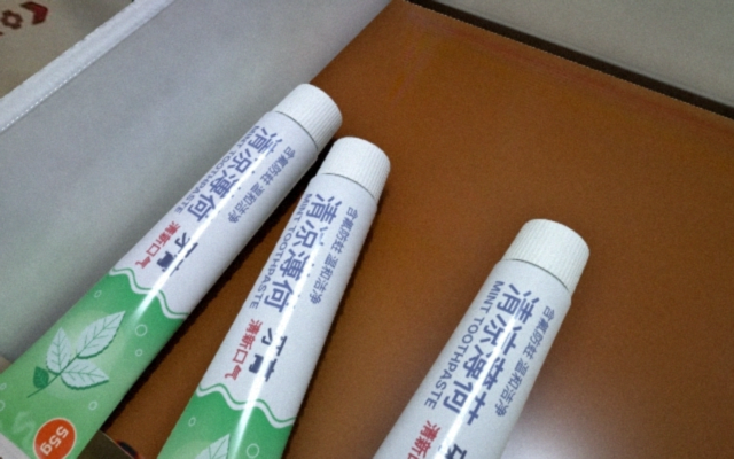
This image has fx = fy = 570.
How far from the camera would you say the spot at (83,267) is?
a) 33.2 centimetres
b) 20.7 centimetres
b)
Ranking the spot at (216,179) and the spot at (427,62) by distance from the camera, which comes out farther?
a) the spot at (216,179)
b) the spot at (427,62)
b)
How big is the depth gap between the spot at (595,92) and the spot at (715,308)?
a) 30.6 centimetres
b) 10.4 centimetres
c) 17.8 centimetres
d) 6.1 centimetres
d)
How far is the spot at (47,374) from me, looking through this camera?
a) 18.8 centimetres
b) 7.7 centimetres
c) 12.0 centimetres
a)
Distance of the spot at (622,441) from the lens?
a) 1.8 centimetres
b) 3.8 centimetres
c) 8.3 centimetres
d) 18.0 centimetres
d)
I'd like to know the distance between the spot at (216,179) and the spot at (595,92).
a) 32.4 centimetres
b) 17.5 centimetres
c) 9.4 centimetres
d) 60.0 centimetres
b)
Work out how far the spot at (622,441) is from the spot at (715,308).
a) 4.1 centimetres
b) 2.6 centimetres
c) 6.2 centimetres
c)
